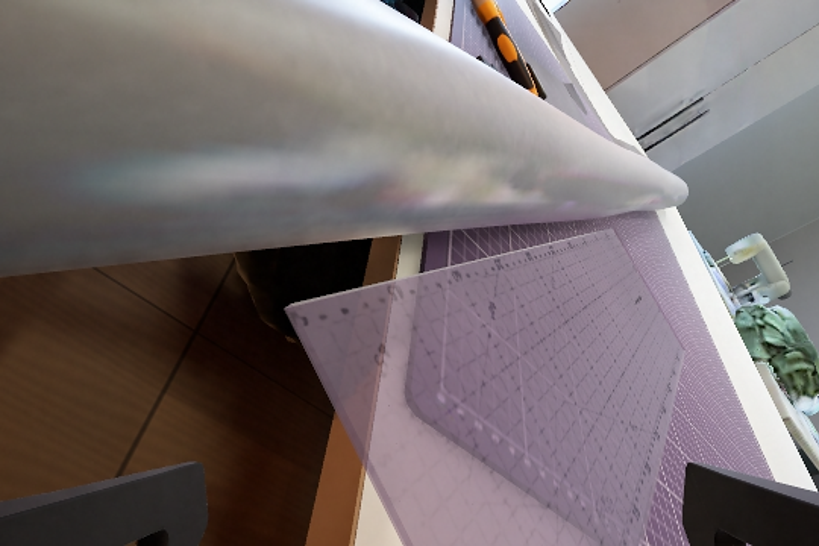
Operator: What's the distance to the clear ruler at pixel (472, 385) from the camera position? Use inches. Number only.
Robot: 7.9
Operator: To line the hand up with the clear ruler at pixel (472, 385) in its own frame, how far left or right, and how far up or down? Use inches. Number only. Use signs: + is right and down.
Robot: [0.2, 0.4]
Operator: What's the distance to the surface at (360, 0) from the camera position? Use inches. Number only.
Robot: 4.5
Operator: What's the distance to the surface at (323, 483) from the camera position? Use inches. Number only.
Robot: 6.0
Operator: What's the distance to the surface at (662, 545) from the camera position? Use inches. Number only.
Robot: 10.8
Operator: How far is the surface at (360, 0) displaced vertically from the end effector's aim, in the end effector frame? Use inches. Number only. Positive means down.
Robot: -3.9
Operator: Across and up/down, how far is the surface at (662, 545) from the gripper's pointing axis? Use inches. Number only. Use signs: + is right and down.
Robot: [4.0, 4.6]
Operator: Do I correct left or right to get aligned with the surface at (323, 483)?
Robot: left
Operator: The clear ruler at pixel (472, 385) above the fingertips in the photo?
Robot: yes
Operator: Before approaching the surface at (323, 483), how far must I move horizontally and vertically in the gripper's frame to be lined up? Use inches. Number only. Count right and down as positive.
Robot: [-1.4, 0.8]
